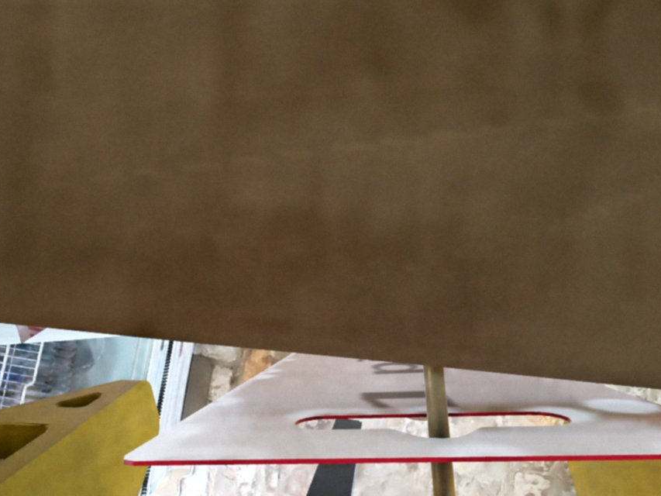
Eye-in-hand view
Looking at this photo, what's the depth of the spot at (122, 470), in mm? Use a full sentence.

The camera is separated from the spot at (122, 470) by 88 mm.

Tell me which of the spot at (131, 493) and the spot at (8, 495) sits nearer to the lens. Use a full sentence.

Measured from the camera, the closer of the spot at (131, 493) and the spot at (8, 495) is the spot at (8, 495).

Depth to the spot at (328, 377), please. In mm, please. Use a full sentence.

The camera is separated from the spot at (328, 377) by 86 mm.

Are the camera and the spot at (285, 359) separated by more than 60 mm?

Yep.

